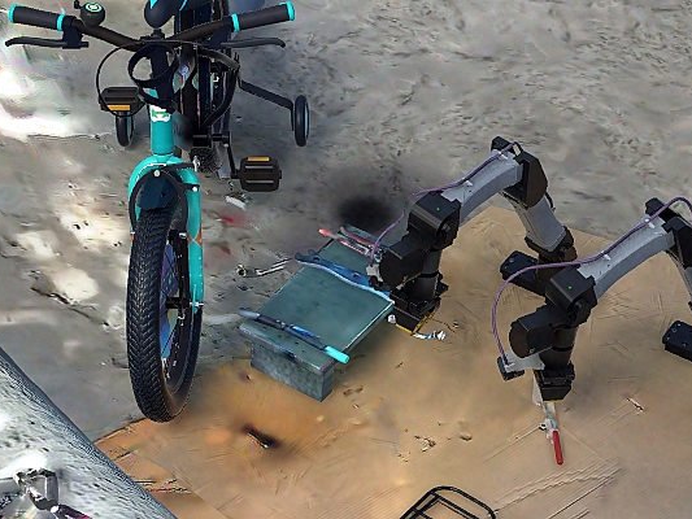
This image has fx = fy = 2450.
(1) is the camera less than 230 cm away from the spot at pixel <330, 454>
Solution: No.
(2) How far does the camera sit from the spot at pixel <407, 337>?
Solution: 472 cm.
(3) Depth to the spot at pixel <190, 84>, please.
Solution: 470 cm.
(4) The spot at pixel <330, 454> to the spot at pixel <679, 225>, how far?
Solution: 76 cm.
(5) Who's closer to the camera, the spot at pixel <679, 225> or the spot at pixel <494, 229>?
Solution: The spot at pixel <679, 225>.
